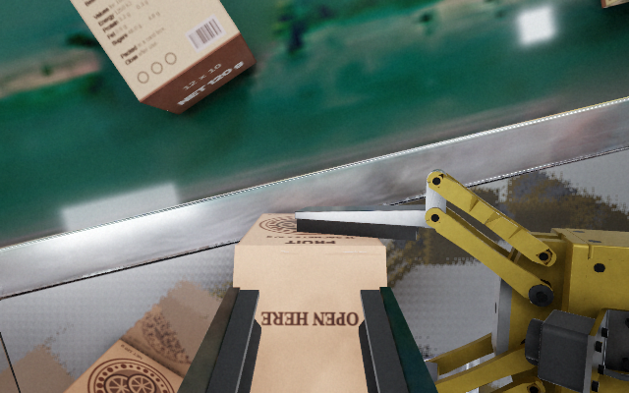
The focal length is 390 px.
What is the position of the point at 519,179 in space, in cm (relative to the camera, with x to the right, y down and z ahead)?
(16.4, -1.4, 31.1)

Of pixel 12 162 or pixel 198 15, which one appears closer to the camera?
pixel 198 15

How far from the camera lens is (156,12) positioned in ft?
0.75

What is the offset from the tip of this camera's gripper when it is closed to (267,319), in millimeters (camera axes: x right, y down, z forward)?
(-20, 12, 25)

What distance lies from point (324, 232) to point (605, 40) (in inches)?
10.73

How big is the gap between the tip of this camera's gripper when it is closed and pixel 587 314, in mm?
125

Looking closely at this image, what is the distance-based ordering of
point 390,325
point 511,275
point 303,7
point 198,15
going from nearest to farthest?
point 390,325 → point 511,275 → point 198,15 → point 303,7

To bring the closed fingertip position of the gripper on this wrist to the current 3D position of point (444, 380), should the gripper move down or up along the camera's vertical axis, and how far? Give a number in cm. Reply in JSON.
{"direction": "down", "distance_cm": 5.1}

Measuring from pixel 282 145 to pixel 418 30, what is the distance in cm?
13.7

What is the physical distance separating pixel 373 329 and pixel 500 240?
0.23 metres

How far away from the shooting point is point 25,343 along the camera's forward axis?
32.2 centimetres

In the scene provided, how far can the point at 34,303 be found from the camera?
31.9 centimetres

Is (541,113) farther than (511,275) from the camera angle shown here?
Yes

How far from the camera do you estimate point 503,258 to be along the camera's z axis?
186 millimetres

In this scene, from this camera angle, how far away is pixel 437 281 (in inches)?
12.59

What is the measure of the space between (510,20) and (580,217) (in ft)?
0.55

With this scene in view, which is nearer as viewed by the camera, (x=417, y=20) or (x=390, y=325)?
(x=390, y=325)

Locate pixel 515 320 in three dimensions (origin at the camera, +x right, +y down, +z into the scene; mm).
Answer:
(99, 61, 191)

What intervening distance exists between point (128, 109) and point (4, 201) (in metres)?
0.12

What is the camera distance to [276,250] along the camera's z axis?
18.8 cm

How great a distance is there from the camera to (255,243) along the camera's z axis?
19.7 centimetres

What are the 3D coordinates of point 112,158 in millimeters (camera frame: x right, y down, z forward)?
(-159, -30, 307)

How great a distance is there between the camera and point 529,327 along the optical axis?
16.6 cm

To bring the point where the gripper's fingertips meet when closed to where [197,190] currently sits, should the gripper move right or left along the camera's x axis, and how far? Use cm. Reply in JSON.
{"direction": "left", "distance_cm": 9.1}

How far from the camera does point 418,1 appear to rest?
29.7 cm

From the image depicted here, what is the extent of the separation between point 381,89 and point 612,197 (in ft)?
0.68

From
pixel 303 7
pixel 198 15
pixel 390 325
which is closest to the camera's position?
pixel 390 325
